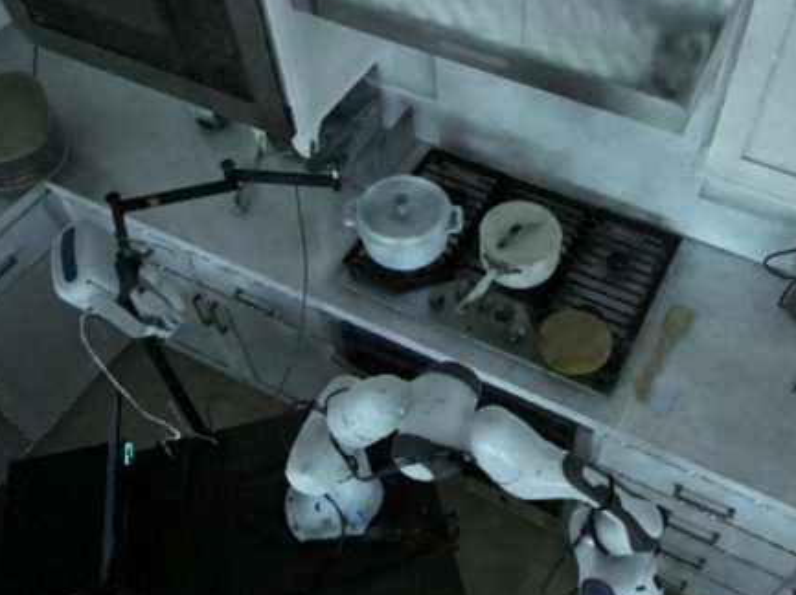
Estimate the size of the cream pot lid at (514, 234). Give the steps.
True span ≈ 20.0 cm
Endpoints: (480, 234), (562, 234)
Span in pixels = 562 - 480 = 82 px
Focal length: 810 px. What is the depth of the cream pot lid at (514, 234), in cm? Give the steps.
Distance = focal length × true span / span in pixels = 810 × 20.0 / 82 = 197.6 cm
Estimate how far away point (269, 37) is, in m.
1.48
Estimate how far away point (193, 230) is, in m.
2.19
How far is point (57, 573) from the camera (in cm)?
177.7
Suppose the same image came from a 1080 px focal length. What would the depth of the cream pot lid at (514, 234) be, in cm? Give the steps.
Distance = focal length × true span / span in pixels = 1080 × 20.0 / 82 = 263.4 cm
